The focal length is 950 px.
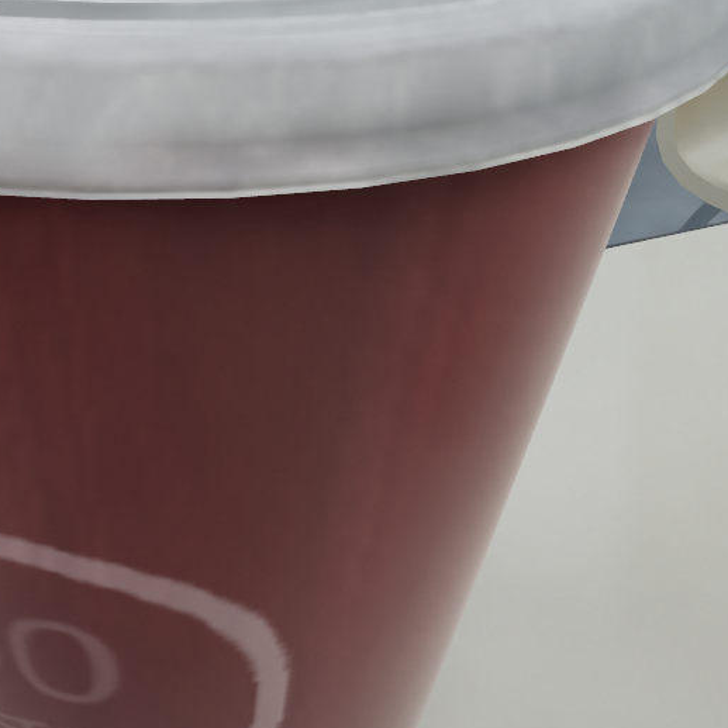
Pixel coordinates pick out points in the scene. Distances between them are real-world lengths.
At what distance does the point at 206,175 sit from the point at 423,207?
14 millimetres

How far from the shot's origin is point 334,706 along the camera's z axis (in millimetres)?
86

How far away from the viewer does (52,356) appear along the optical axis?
0.164 ft

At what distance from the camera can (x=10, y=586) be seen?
6.6 cm

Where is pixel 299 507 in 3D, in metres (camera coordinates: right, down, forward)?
(-0.005, 0.009, 0.063)

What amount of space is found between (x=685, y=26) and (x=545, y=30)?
0.011 m

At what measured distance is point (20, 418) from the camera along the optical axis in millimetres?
54

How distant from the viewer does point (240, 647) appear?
2.88 inches

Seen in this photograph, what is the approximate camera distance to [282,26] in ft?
0.130

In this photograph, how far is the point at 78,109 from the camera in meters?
0.037

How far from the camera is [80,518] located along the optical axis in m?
0.060

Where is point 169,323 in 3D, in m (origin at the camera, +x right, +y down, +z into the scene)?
(-0.010, -0.002, 0.049)

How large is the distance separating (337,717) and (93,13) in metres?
0.066

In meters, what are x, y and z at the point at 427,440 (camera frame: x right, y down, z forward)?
(0.004, 0.005, 0.065)

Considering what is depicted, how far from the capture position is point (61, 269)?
0.046 m

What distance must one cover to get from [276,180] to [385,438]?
26 millimetres
